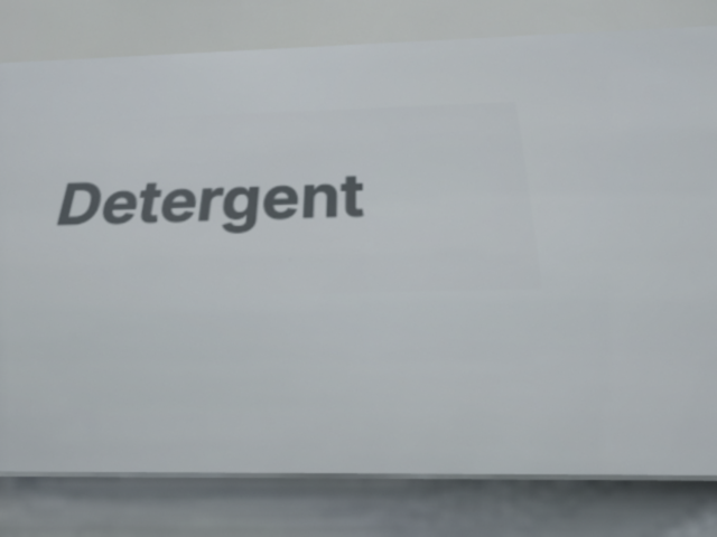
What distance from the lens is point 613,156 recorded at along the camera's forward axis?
0.089 metres

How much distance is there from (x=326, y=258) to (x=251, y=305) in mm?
15

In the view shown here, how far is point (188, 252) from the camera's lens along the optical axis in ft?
0.288

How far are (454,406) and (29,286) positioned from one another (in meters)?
0.077

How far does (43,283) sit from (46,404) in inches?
0.85

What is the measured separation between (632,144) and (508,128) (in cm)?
2.2

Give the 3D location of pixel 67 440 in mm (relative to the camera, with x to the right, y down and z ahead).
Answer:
(-47, 28, 79)

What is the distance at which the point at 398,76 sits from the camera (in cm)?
10.0

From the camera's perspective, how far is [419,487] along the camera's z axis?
0.110 meters

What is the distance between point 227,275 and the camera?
8.6 centimetres

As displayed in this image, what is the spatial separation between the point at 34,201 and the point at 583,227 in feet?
0.335

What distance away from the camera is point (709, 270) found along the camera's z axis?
80 mm

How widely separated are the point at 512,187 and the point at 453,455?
47 mm

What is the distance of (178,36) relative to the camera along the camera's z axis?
72.4 centimetres

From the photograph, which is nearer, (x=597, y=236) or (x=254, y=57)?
(x=597, y=236)

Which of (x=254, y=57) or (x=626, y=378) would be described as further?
(x=254, y=57)

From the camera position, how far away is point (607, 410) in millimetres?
74

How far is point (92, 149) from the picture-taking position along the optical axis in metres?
0.098

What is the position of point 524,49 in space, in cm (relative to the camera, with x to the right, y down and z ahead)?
(3.4, -4.5, 10.0)

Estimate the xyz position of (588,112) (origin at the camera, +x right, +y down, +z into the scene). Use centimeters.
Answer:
(4.4, -3.0, 9.3)
